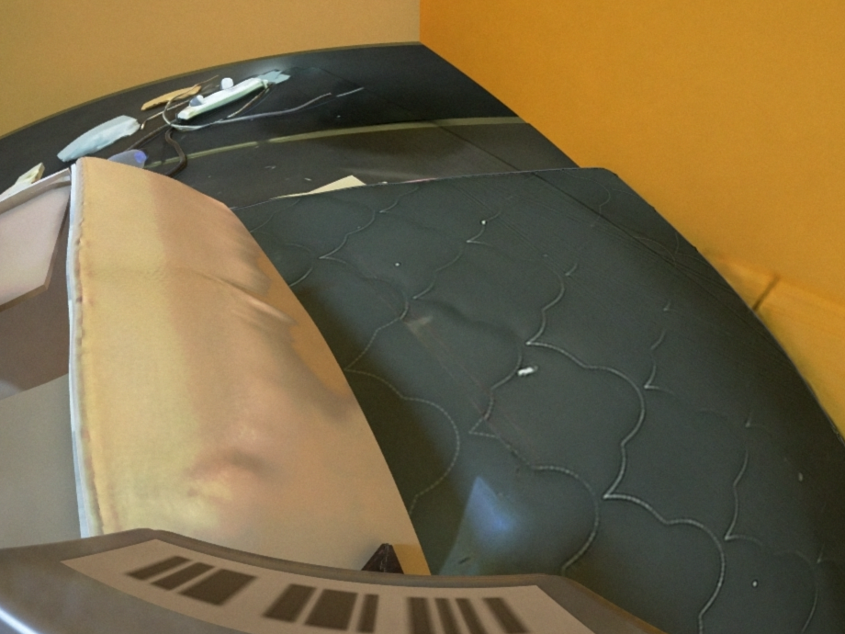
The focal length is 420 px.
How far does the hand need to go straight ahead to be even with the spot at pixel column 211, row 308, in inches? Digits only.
1.2
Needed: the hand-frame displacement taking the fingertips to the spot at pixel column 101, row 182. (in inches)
left: 7.1; up: 6.5; forward: 2.2
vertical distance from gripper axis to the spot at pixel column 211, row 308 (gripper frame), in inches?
up: 3.6
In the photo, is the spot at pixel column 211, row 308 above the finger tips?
yes
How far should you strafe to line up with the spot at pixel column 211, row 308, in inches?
left: 3.2
